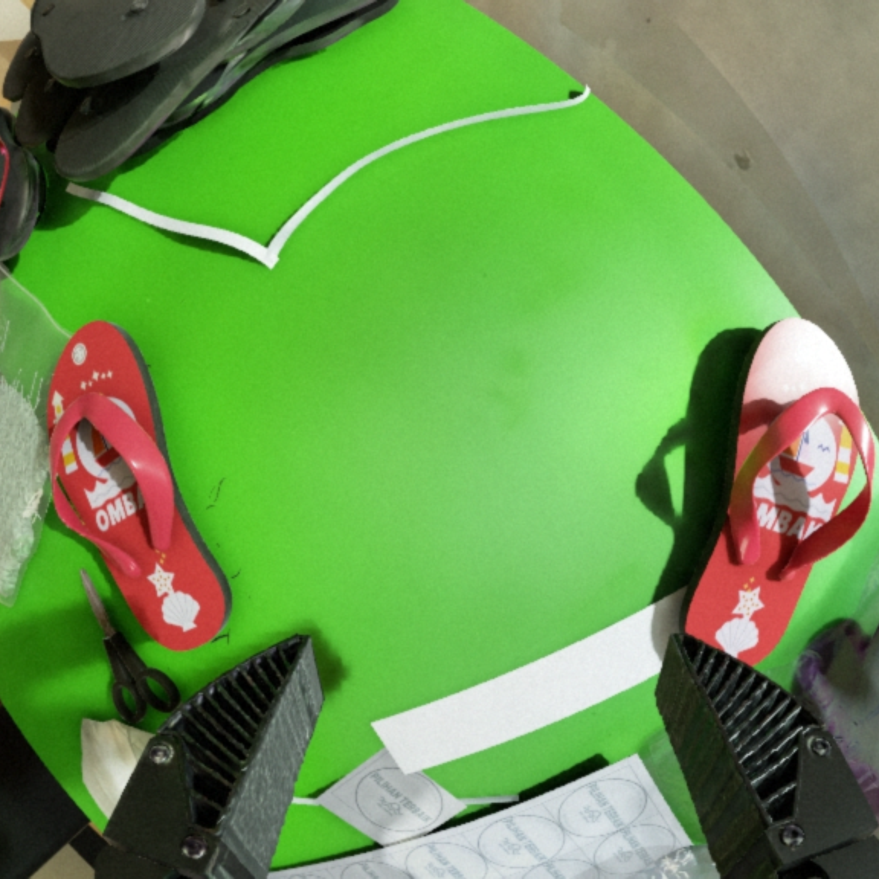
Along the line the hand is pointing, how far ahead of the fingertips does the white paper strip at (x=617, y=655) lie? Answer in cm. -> 5.9 centimeters.
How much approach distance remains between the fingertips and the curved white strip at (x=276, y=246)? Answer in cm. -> 12.5 centimeters.
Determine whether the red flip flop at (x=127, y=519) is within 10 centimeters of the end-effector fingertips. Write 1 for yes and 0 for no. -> 0
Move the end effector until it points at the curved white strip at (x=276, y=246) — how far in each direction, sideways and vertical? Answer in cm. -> 10.3 centimeters left and 12.0 centimeters up.
